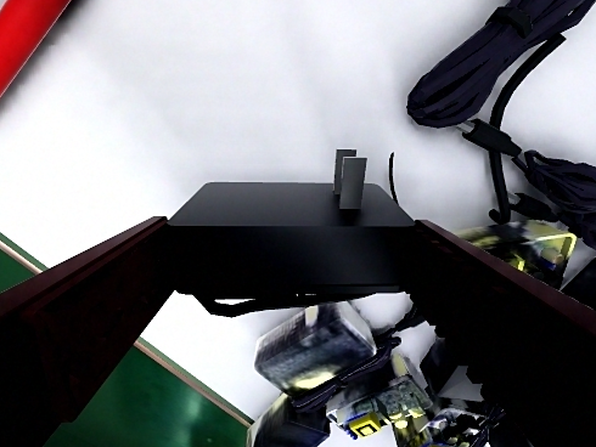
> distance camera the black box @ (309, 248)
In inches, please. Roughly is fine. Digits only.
3
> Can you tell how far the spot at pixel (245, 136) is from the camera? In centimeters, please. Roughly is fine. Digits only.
12
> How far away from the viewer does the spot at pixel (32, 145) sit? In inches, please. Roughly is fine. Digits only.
5
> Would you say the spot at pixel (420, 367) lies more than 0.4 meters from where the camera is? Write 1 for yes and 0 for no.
0
